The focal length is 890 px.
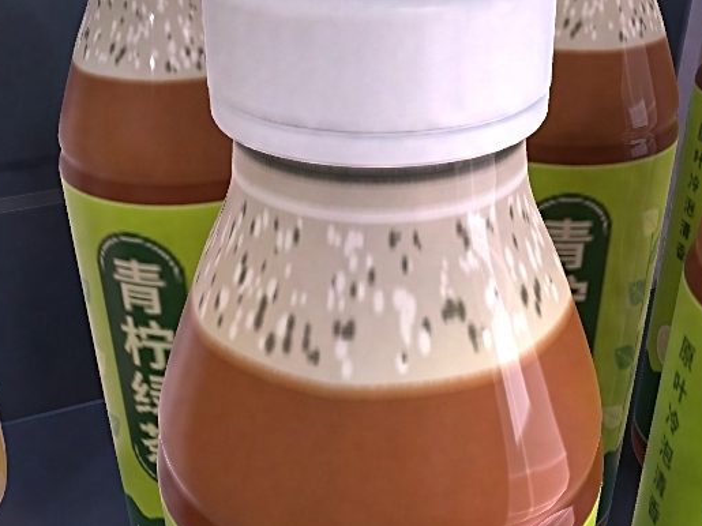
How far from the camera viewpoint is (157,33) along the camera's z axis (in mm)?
194

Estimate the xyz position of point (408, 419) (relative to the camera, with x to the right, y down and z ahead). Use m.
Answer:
(0.006, 0.017, 0.096)

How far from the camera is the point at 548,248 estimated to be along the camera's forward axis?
108 millimetres

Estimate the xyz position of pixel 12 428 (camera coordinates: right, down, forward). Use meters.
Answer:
(-0.139, 0.069, 0.367)

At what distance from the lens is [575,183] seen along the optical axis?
0.220 m

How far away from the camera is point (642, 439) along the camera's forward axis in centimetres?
32.6

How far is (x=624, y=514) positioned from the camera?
316 mm

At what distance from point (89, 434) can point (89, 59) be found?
205 mm

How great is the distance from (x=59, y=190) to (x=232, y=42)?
28.0cm

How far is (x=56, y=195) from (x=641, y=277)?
0.733 feet

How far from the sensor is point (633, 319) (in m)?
0.249

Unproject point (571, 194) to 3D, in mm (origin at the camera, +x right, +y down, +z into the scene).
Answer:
(55, -17, 221)

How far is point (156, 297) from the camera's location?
8.37 inches

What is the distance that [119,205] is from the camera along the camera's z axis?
0.203m

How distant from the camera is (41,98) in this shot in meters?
0.329
